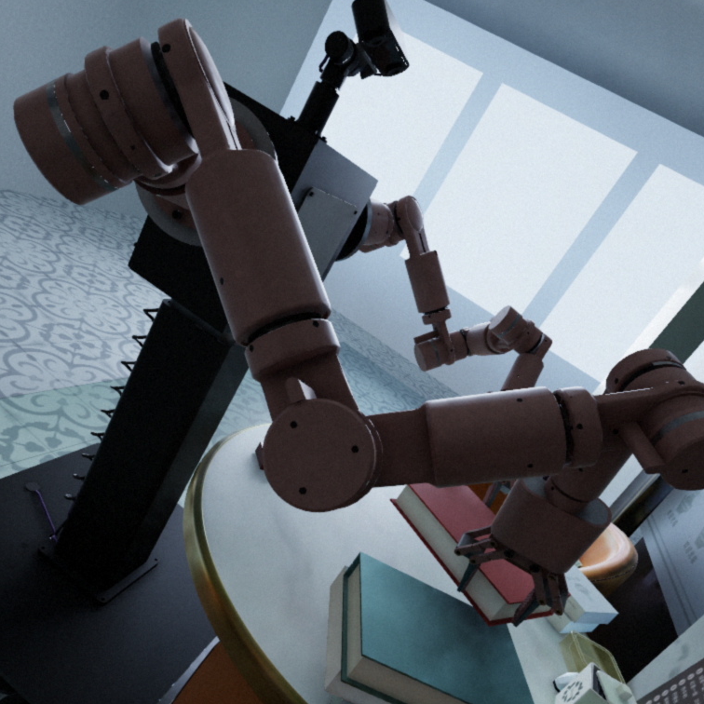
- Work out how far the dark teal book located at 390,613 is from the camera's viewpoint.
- Approx. 56.4 centimetres.
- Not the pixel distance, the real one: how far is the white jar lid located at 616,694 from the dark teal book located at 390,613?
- Approx. 40.4 centimetres.
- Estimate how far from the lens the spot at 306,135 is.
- Approx. 67.7 centimetres.
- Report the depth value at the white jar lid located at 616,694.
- Approx. 71.9 centimetres.
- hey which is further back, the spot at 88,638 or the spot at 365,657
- The spot at 88,638.
